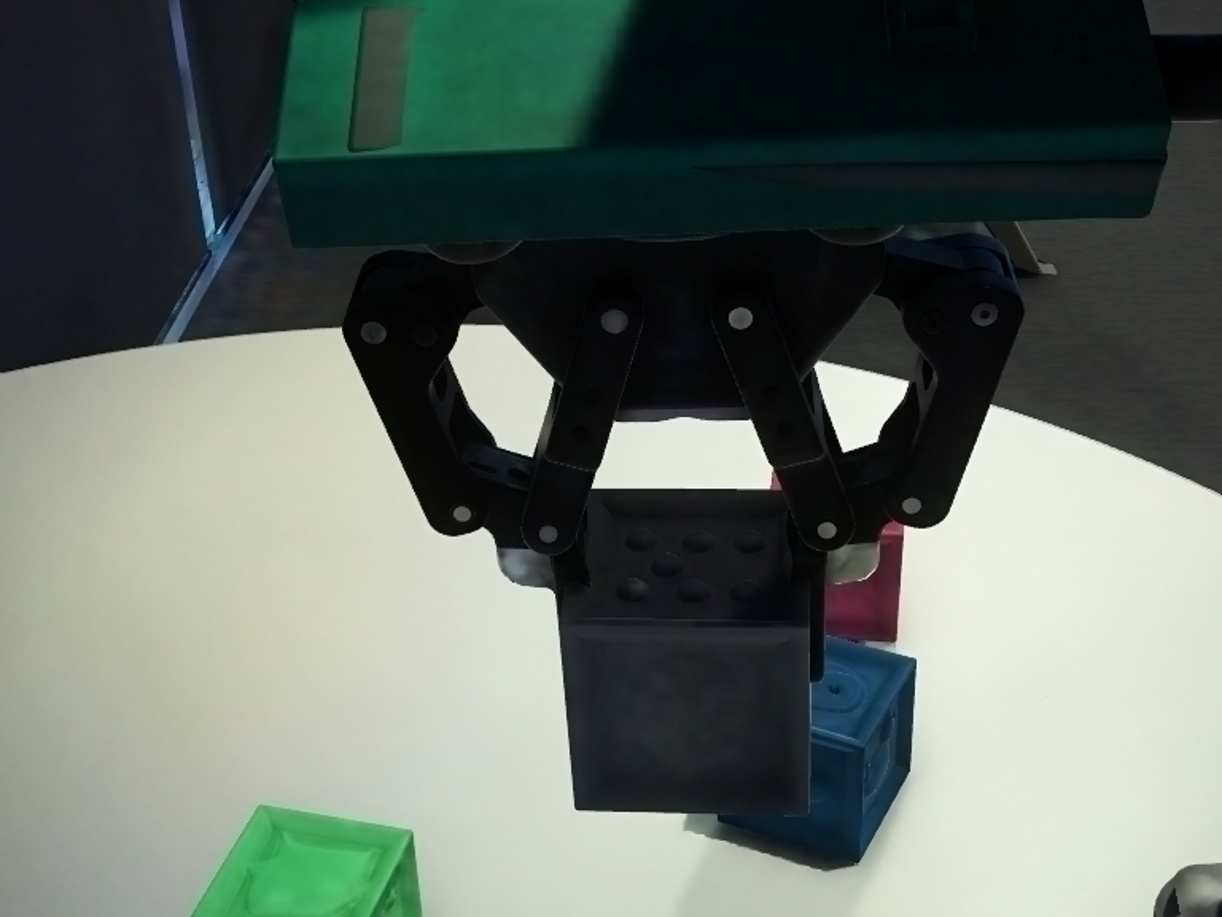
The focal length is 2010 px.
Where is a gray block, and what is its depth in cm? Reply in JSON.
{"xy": [708, 588], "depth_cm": 44.5}
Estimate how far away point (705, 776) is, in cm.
45.6
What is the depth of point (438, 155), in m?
0.294
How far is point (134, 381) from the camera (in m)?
1.009
